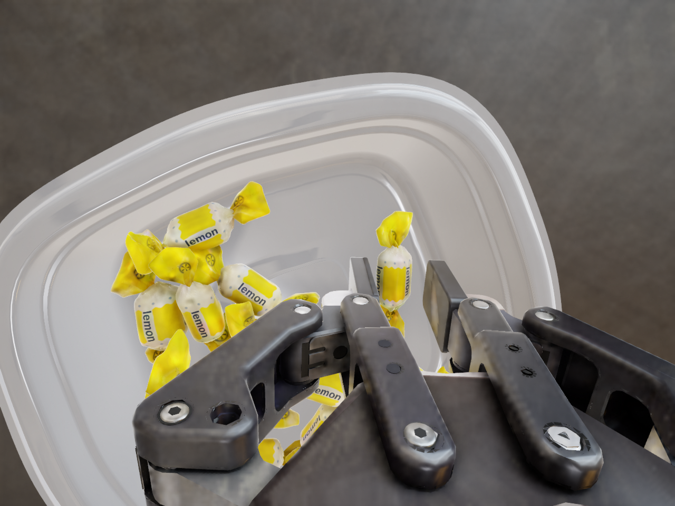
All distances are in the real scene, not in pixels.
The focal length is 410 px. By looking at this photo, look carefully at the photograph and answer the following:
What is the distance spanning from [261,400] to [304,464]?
35 mm

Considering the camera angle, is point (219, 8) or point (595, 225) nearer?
point (219, 8)

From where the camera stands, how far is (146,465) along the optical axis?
0.275ft

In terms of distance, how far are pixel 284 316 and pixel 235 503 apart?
5.0cm

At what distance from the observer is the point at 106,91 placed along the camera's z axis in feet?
0.497

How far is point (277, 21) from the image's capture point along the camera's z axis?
6.22 inches

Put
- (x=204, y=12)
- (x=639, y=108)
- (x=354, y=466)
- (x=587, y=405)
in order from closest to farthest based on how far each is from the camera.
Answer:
(x=354, y=466), (x=587, y=405), (x=204, y=12), (x=639, y=108)

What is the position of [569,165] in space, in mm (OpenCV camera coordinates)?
(109, -41, 194)

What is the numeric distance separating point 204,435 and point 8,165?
0.139 metres

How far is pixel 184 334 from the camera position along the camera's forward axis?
0.145m

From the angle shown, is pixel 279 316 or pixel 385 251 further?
pixel 385 251

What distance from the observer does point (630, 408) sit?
0.365ft

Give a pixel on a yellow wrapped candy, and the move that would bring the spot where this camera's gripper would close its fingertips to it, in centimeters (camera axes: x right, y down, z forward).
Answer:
[190, 227], offset (-7.7, -2.1, -2.4)

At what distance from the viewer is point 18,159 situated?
150mm

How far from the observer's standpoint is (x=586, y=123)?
19.1cm

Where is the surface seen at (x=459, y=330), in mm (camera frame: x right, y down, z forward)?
(38, 24, 130)

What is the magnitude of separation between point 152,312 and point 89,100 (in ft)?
0.267

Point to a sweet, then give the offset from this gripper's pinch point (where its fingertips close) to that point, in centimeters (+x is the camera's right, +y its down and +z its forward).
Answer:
(391,232), offset (-0.2, -2.0, -0.3)

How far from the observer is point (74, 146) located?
15.3 cm
